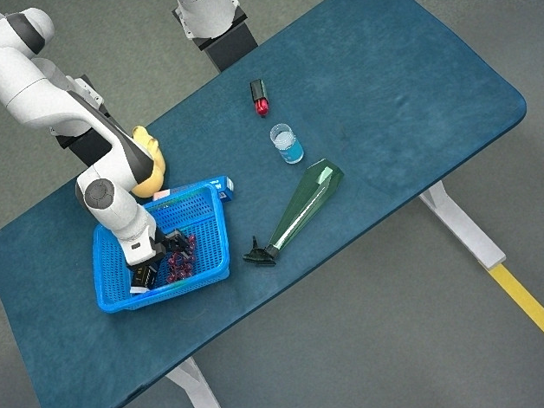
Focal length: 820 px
1. Could you tell me how far apart the dark block near column 261, row 108 and the blue basket near column 213, row 192 really are, in metres? Just the number.
0.31
2. What distance separates the blue basket near column 213, row 192 from the camera, in metres? Just the number.
2.01
3. Given 3 meters, is the green spray bottle near column 320, row 187 nearer the camera than that? (yes/no)
yes
4. How far is the surface at column 450, row 223 from where the picture was taken, in metres? Just the number.
2.64
5. need distance the clear plastic jar near column 282, row 134 to the green spray bottle near column 320, row 187
(in metres) Just the number.
0.20
6. From where this photo was taken, how far away is the clear plastic jar near column 282, row 134, in metres? Just the number.
2.07
7. What is the depth value of the surface at column 301, row 58, in metres? Just the number.
2.27
